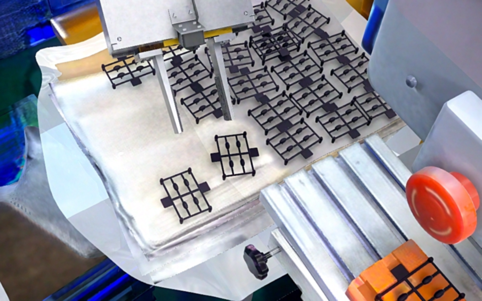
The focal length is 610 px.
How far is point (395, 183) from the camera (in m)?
0.622
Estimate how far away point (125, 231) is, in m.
0.763
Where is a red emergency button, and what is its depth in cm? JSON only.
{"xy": [441, 199], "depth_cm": 27.7}
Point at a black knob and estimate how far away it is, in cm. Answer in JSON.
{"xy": [252, 255], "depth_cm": 57.0}
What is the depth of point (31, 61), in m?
1.887
